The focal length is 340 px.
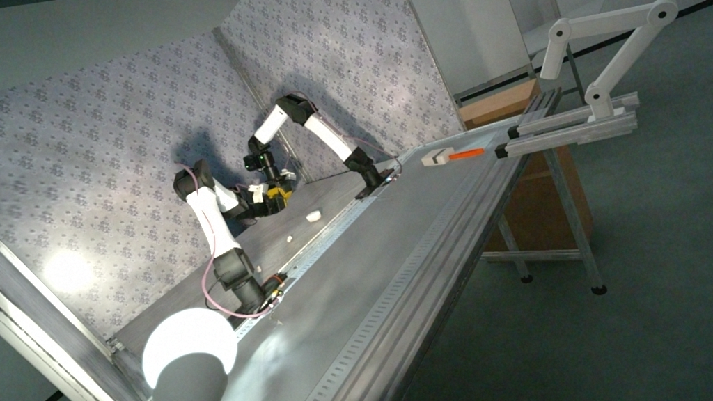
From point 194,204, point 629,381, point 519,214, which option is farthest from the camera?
point 519,214

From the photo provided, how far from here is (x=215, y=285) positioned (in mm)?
1198

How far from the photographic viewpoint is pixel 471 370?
131.8 cm

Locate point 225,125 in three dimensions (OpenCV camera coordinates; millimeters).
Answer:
(-668, -383, 1748)

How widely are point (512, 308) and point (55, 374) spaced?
1505mm

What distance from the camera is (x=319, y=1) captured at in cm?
136.3

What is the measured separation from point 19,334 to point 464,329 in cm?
145.8

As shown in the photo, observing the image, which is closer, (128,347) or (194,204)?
(194,204)

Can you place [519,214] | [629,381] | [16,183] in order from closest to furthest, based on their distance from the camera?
[629,381] < [16,183] < [519,214]

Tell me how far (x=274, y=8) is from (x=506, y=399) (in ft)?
5.868

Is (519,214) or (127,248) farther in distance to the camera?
(519,214)

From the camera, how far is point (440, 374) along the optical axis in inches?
53.98

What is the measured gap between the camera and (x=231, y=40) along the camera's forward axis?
1.766 meters

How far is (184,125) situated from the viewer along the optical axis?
1.608m

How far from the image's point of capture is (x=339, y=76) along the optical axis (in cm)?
151.7

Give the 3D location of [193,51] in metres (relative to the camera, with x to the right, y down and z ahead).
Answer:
(-0.805, -0.736, 1.684)

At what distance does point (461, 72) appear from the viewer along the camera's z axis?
2235 millimetres

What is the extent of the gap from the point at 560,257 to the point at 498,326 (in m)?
0.378

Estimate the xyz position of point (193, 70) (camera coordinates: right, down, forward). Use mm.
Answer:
(-798, -635, 1671)

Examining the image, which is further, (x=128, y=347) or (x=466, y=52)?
(x=466, y=52)

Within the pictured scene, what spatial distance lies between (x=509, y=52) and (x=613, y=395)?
5.823 feet

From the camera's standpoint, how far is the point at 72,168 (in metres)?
1.304

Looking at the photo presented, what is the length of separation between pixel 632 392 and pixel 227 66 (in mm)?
2109
